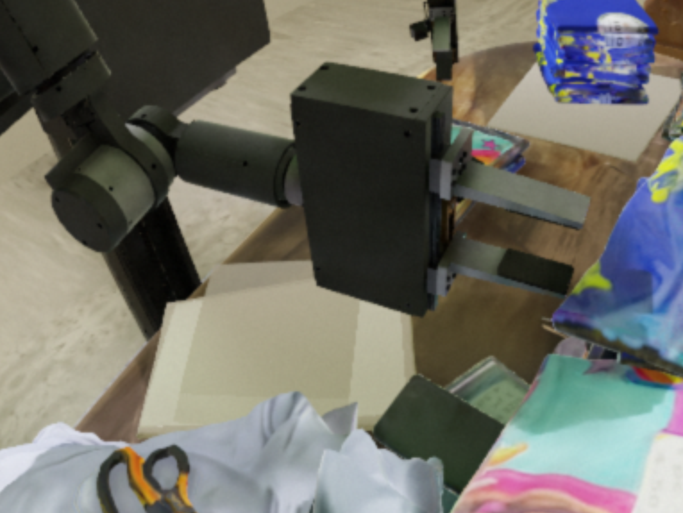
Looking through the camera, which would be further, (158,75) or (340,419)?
(158,75)

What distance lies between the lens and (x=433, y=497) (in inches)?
12.31

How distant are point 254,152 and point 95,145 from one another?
0.382 ft

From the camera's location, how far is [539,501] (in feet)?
0.849

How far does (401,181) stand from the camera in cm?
36.1

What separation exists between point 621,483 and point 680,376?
90 millimetres

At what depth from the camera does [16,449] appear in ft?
1.854

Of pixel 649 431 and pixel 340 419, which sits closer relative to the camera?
pixel 649 431

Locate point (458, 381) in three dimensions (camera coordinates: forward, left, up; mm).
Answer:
(620, -114, -123)

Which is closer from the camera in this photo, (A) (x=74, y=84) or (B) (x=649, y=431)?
(B) (x=649, y=431)

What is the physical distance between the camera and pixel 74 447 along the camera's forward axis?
1.820 ft

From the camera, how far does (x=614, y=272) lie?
0.344 metres

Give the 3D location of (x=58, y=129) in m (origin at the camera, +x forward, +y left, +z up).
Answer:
(0.755, 0.359, 0.158)

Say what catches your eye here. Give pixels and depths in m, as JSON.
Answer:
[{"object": "mint pack", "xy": [674, 479], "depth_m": 0.236}]

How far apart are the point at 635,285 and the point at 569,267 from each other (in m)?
0.057

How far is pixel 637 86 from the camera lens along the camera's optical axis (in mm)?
1001

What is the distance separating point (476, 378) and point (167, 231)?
0.726m

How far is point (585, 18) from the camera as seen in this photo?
951 mm
